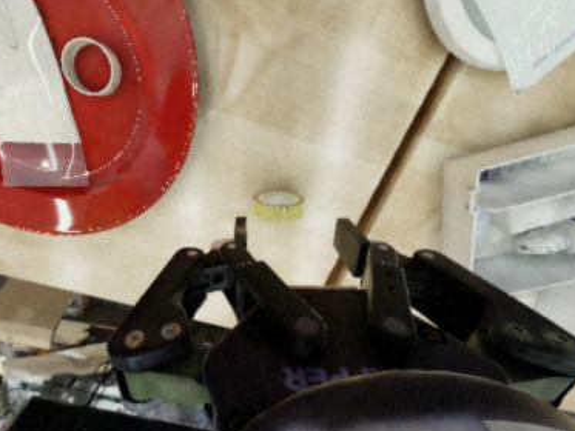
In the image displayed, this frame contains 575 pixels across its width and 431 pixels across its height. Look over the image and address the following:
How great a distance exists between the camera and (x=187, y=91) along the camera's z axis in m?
0.17

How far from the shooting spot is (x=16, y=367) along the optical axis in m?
1.12

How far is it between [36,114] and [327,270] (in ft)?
0.99

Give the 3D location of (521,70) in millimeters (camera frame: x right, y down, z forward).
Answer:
(158, -102, 207)

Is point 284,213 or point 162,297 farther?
point 284,213

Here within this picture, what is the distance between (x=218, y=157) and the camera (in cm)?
21.6

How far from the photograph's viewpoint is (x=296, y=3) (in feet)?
0.61

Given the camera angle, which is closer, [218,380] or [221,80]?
[218,380]

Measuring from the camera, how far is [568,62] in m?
0.24

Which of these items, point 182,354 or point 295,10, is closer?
point 182,354

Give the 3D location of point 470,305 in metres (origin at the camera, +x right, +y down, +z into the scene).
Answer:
(0.073, 0.038, 0.118)

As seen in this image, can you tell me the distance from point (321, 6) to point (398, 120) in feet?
0.35

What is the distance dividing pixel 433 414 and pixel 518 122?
0.30 m

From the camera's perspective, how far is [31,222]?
0.599ft

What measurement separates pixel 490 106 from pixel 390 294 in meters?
0.23

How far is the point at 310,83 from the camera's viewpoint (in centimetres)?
20.8

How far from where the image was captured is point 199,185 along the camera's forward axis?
0.731 ft
